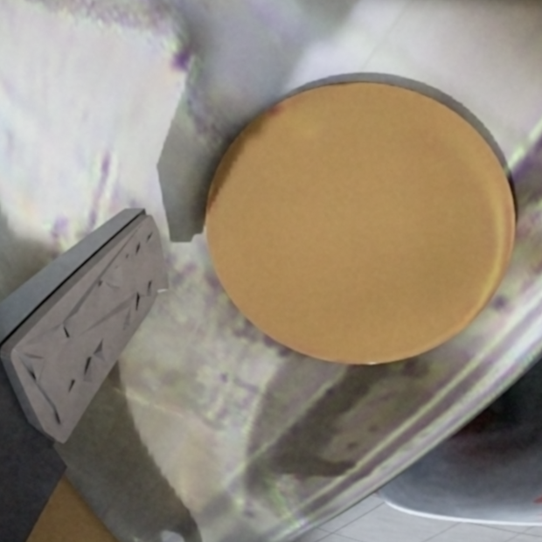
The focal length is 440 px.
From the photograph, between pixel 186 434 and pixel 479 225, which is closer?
pixel 479 225

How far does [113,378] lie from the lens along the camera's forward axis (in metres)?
0.115

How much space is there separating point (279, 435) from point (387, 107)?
87 mm

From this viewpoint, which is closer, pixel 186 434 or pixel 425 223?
pixel 425 223

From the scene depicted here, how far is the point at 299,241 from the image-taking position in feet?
0.257

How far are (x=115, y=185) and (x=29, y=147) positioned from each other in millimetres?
24

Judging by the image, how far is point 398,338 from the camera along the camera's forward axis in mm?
85

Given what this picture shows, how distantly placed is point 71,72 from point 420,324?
8.5 cm

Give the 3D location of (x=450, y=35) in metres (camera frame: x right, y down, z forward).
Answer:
(0.028, -0.037, 0.057)

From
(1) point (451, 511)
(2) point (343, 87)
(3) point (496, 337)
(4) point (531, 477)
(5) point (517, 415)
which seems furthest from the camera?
(1) point (451, 511)

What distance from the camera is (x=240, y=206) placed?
0.077 meters

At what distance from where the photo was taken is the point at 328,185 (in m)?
0.072

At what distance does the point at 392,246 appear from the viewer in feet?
0.246

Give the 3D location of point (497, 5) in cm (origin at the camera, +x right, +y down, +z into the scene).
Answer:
(3.5, -4.2, 5.3)

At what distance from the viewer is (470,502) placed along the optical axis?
31.2cm

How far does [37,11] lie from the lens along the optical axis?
0.227 feet

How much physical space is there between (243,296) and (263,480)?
71 millimetres

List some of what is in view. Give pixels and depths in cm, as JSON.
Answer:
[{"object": "tan disc", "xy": [381, 177], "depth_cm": 6.9}]
